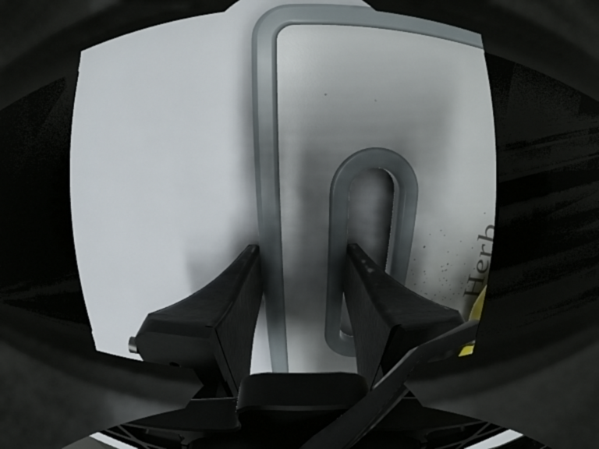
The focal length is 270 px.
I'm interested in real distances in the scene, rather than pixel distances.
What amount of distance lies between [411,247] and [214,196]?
9.3 centimetres

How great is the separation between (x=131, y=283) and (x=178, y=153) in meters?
0.09

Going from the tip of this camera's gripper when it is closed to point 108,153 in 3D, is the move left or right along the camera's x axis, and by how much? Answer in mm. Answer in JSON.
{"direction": "left", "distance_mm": 101}

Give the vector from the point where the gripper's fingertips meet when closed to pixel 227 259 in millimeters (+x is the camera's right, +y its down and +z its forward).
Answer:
(-38, 0, 2)

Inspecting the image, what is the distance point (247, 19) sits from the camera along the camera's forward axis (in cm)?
9.3

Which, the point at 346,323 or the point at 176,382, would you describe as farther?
the point at 346,323

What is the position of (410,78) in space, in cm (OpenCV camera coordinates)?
(4.4, -5.8, 9.2)

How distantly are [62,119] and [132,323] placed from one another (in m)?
0.18

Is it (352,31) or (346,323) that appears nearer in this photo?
(352,31)

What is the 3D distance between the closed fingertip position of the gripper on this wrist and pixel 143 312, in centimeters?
11.0

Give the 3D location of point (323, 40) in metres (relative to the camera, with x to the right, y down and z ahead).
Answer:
(0.009, -0.071, 0.088)

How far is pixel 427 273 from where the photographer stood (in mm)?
121

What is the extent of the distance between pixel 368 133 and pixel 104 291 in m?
0.18

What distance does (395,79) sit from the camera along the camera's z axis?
0.09 metres

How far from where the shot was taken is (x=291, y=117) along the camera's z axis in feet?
0.32

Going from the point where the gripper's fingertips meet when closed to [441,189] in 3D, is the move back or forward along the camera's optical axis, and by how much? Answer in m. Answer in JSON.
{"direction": "back", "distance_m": 0.023}

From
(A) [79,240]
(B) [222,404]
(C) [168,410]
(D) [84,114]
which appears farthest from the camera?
(A) [79,240]

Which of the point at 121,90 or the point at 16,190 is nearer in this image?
the point at 16,190

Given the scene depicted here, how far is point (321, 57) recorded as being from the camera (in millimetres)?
90

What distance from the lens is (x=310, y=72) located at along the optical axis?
0.09 m

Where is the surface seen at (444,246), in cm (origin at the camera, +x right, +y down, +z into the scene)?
(6.9, 1.0, 11.6)

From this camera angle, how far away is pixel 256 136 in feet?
0.33

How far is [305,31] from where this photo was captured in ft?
0.28

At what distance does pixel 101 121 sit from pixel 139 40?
4.5 cm

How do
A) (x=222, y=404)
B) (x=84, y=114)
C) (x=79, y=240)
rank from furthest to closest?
(x=79, y=240)
(x=84, y=114)
(x=222, y=404)

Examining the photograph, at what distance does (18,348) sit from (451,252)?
143 millimetres

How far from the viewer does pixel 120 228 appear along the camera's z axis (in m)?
0.13
